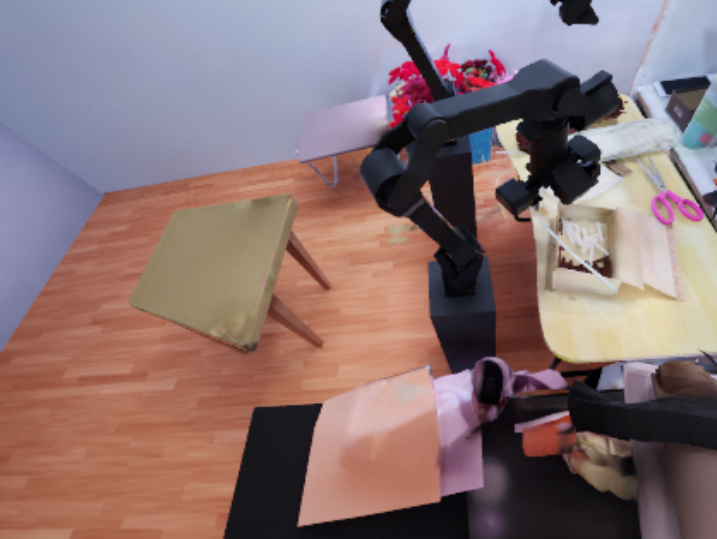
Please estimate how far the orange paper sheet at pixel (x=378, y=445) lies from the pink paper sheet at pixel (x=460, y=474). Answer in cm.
16.8 cm.
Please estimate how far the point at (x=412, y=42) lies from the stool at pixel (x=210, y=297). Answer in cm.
80.9 cm.
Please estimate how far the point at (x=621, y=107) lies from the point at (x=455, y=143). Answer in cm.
44.7 cm.
